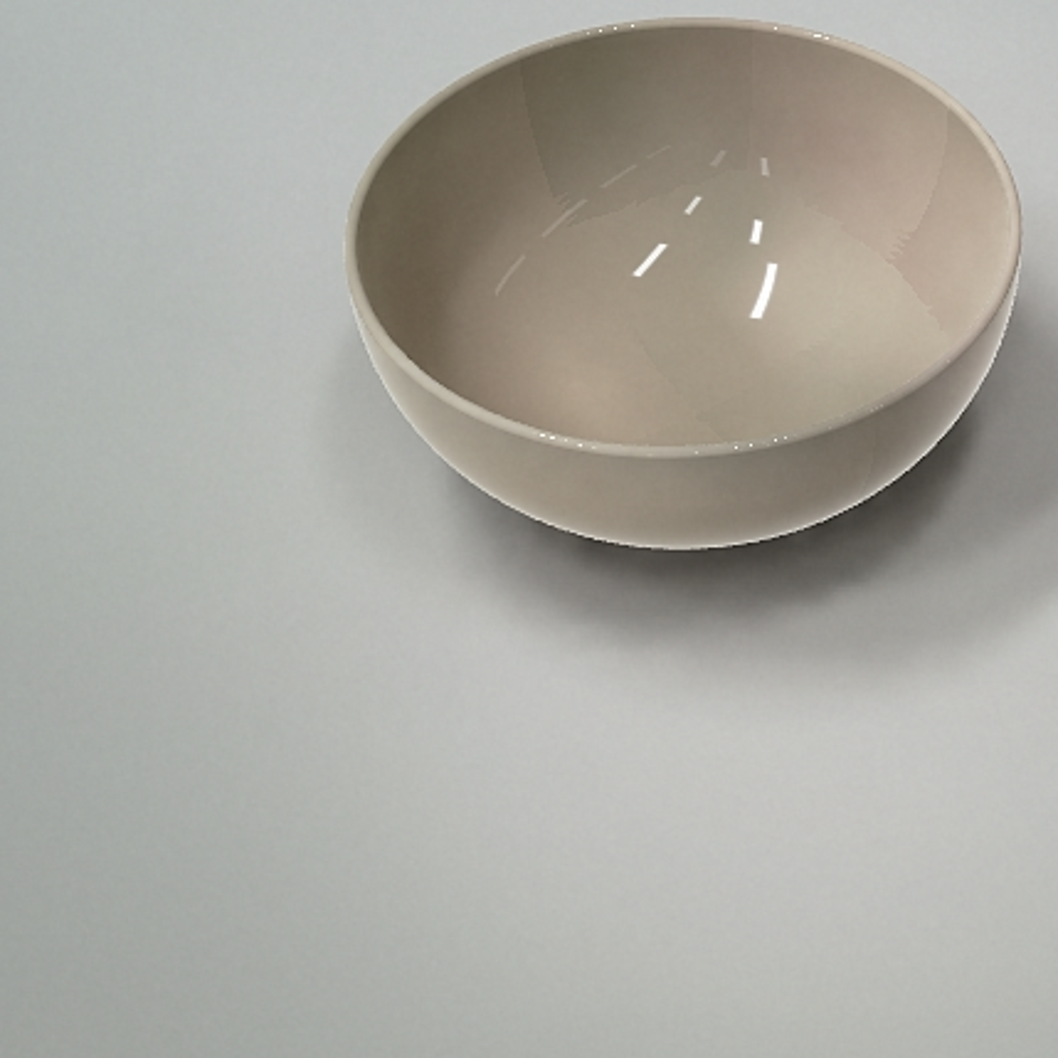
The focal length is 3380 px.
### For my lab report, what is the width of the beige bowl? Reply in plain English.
The span of the beige bowl from edge to edge is 151 mm.

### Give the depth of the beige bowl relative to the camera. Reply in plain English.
The distance between the camera and the beige bowl comes out to 821 mm.

